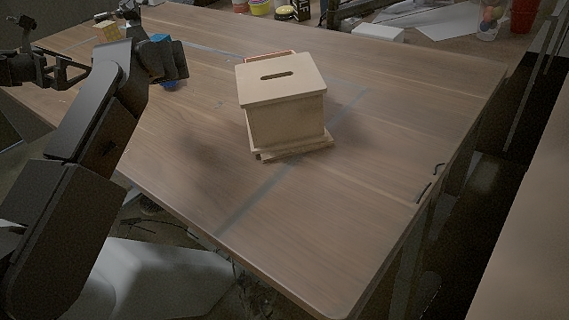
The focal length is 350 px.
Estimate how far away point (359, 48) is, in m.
0.955
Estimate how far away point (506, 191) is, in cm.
162.2
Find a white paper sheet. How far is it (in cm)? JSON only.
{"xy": [436, 25], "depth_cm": 112.6}
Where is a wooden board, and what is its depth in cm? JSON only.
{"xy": [268, 159], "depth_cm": 64.0}
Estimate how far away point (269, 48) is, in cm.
102.4
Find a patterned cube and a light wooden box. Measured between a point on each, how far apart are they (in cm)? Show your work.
Patterned cube: pixel (112, 33), depth ≈ 120.5 cm
Light wooden box: pixel (290, 87), depth ≈ 59.9 cm
Difference in the image plane ≈ 67.6 cm
Depth difference = 120.5 - 59.9 = 60.6 cm
Total distance = sqrt(difference in the image plane^2 + depth difference^2) = sqrt(67.6^2 + 60.6^2) = 90.8 cm
